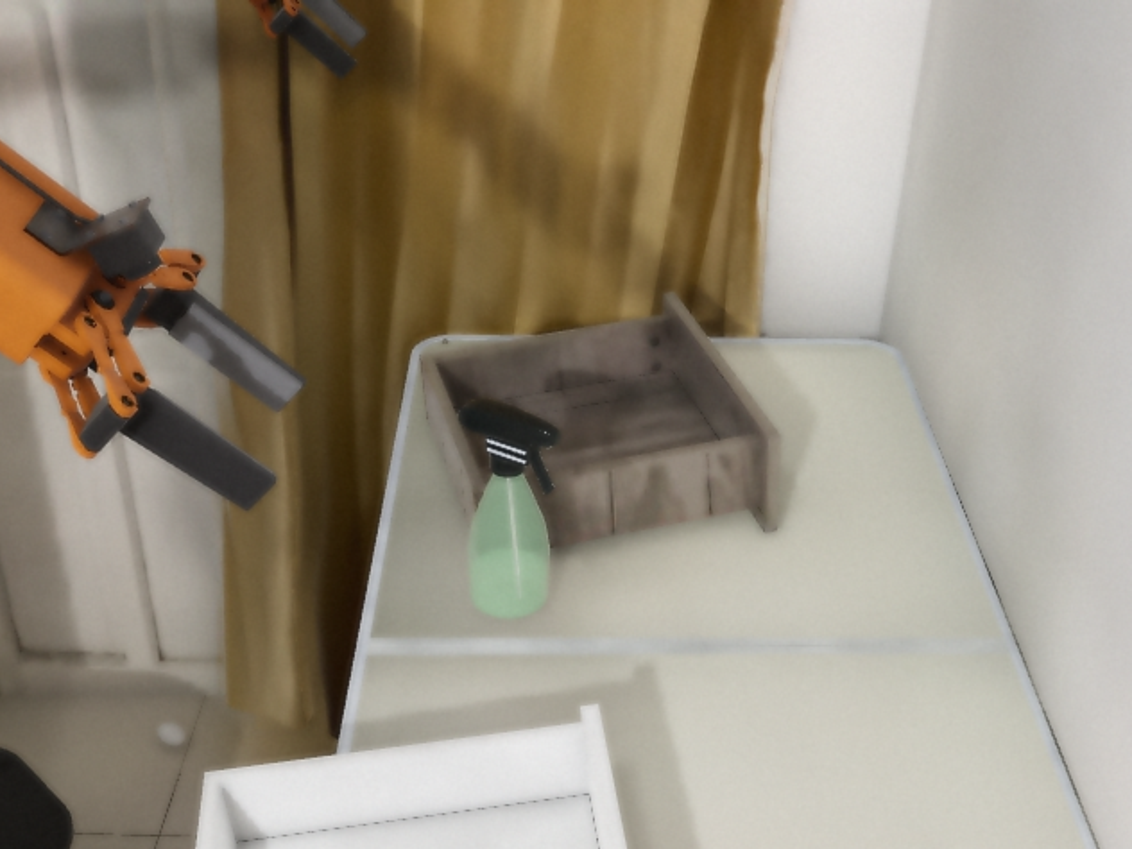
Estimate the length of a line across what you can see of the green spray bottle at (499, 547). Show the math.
True size ≈ 7.4 cm
Edges: (467, 547), (549, 547)
Apparent size = 549 - 467 = 82 px
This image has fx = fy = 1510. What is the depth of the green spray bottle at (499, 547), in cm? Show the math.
Distance = focal length * true size / apparent size = 1510 * 7.4 / 82 = 136.3 cm
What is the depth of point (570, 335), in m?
1.671
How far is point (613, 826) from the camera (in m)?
1.045
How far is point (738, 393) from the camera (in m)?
1.530
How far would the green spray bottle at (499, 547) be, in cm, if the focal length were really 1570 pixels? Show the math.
Distance = focal length * true size / apparent size = 1570 * 7.4 / 82 = 141.7 cm
